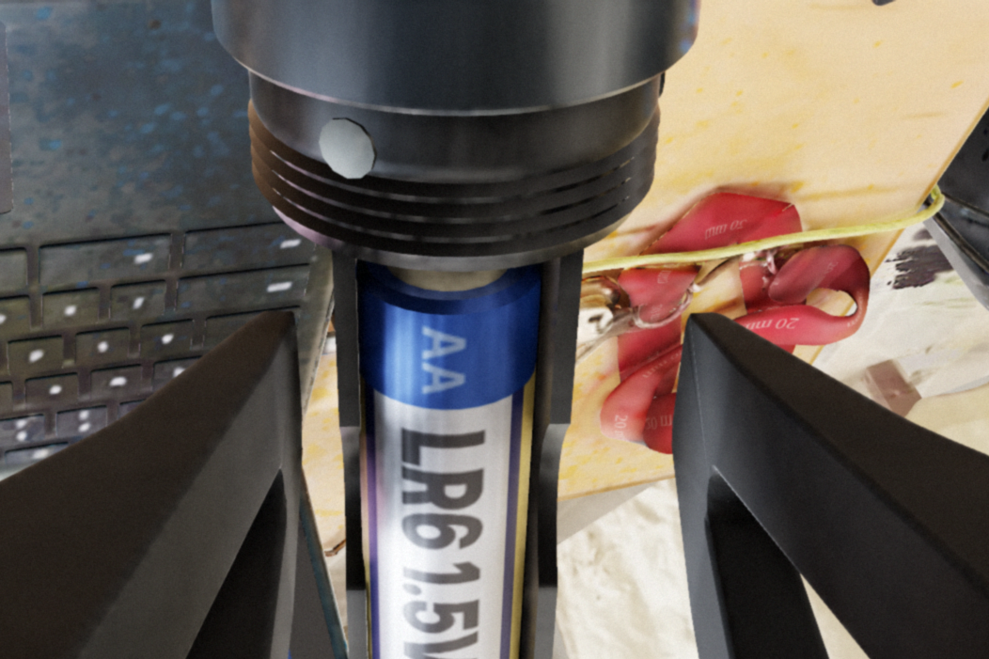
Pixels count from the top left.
The lateral offset of the cable from the gripper fingertips is 18.4 centimeters right.
The straight-line distance between the gripper tips and the surface at (167, 146) is 24.4 centimeters.
The forward offset of the cable from the gripper's fingertips along the approach axis is 35.0 centimeters.
Measured against the claw, the surface at (845, 269) lies right.
Centering the tool tip on the surface at (57, 164) calls for a sideways translation of 9.8 centimeters left.
In the pointing direction, the distance still to close between the jaws and the surface at (845, 269) is 35.7 centimeters.
The forward offset of the surface at (57, 164) from the gripper's fingertips along the approach axis is 20.8 centimeters.
